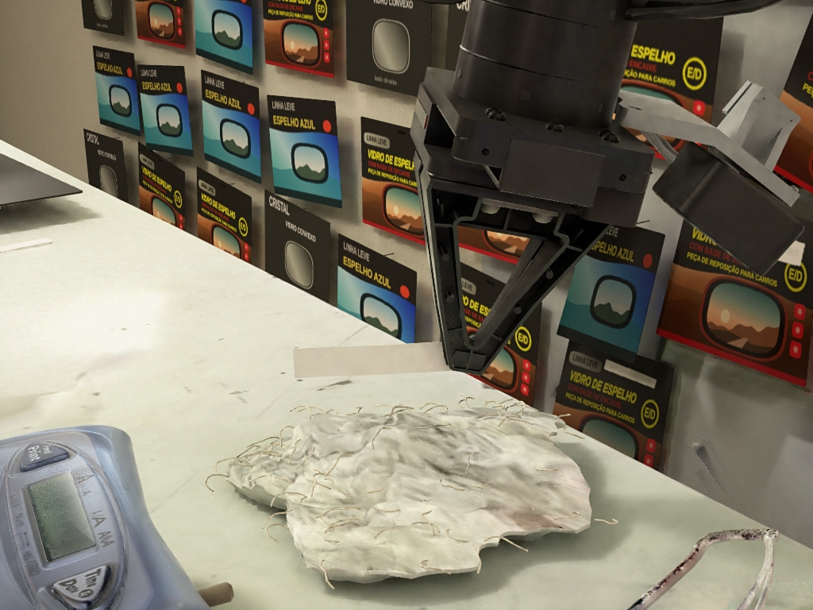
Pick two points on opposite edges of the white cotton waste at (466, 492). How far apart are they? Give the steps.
Actual span ≈ 12.6 cm
Opposite edges: (251, 498), (590, 489)
Span in pixels = sqrt((590 - 251)^2 + (498 - 489)^2) = 339 px
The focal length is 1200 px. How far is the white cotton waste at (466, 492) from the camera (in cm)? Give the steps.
Distance from the camera = focal length * actual span / span in pixels = 1200 * 12.6 / 339 = 44.6 cm
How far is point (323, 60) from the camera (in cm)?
211.0
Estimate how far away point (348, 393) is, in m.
0.549
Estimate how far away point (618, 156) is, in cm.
37.6
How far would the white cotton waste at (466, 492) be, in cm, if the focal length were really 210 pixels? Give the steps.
Distance from the camera = focal length * actual span / span in pixels = 210 * 12.6 / 339 = 7.8 cm
